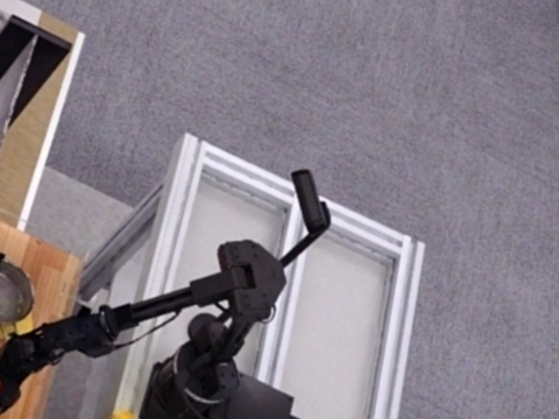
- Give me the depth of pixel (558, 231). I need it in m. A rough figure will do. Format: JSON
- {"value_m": 4.6}
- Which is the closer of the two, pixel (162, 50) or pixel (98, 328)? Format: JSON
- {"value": "pixel (98, 328)"}
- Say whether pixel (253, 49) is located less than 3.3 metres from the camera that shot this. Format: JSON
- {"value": false}
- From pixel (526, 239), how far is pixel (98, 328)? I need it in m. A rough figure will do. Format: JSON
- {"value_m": 1.8}
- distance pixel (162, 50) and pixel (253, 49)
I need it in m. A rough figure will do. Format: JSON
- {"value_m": 0.2}
